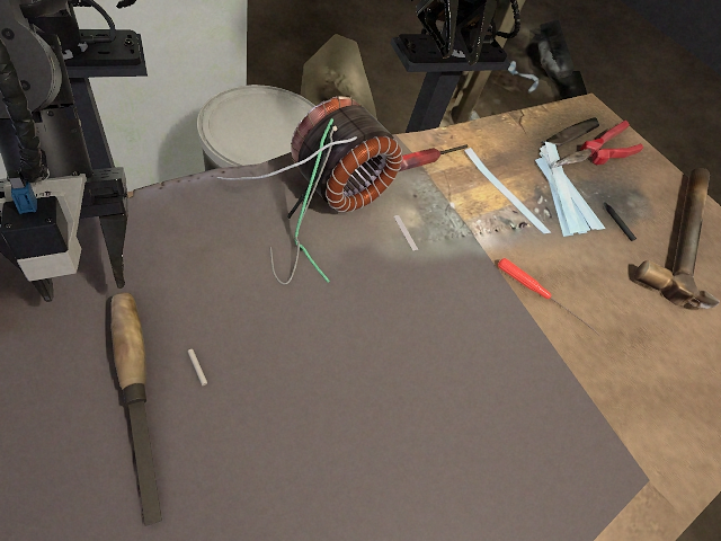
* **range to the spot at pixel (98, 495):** 37.2 cm.
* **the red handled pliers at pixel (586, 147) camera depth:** 74.9 cm.
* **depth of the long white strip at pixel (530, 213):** 65.9 cm.
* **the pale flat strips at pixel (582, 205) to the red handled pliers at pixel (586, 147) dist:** 12.4 cm.
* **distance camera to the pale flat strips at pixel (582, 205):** 68.7 cm.
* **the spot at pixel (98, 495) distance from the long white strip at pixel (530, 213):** 58.6 cm.
